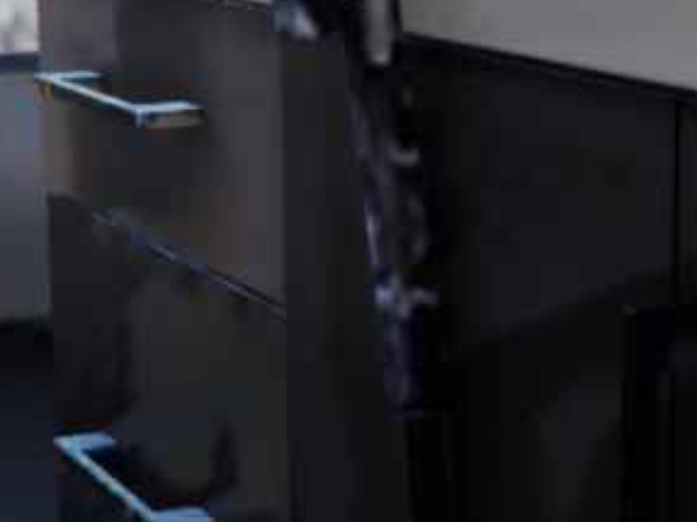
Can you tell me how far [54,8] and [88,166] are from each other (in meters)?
0.117

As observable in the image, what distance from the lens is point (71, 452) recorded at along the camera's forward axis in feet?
4.999

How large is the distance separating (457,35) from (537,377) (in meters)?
0.149

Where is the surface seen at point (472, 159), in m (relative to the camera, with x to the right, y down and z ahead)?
(0.053, -0.044, 1.014)

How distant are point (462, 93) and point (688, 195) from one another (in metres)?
0.182

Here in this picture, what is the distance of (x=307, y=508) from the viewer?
4.024ft

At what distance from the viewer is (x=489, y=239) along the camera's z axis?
100.6 cm

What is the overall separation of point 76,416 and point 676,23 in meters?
0.864

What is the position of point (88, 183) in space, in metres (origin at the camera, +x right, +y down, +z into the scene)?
(-0.171, -0.051, 1.543)

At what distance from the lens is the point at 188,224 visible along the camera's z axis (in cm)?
137.3

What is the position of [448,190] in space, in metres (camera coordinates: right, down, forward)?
(0.044, -0.031, 1.038)

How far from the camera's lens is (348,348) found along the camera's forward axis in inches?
45.54

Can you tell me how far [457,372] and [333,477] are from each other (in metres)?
0.165

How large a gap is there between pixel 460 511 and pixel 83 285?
579mm

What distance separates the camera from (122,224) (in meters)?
1.487

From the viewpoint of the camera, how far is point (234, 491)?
1345 millimetres

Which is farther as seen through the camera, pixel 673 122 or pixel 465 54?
pixel 465 54

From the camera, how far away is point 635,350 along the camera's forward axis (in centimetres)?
83.7

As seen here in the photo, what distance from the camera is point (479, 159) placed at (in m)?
1.007
